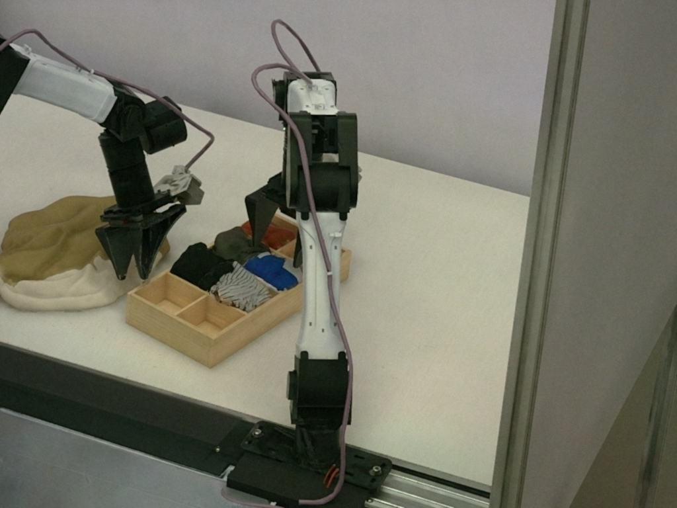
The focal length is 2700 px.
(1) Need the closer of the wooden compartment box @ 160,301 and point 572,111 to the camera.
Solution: Point 572,111.
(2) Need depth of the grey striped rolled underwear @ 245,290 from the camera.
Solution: Approximately 12.6 feet.
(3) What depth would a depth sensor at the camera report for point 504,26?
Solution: Approximately 13.5 feet.
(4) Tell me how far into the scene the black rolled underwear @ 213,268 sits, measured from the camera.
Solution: Approximately 12.7 feet.
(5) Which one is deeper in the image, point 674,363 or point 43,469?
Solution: Point 674,363.
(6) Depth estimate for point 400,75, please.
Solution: Approximately 13.9 feet.
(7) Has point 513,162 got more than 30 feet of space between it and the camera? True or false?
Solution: False.
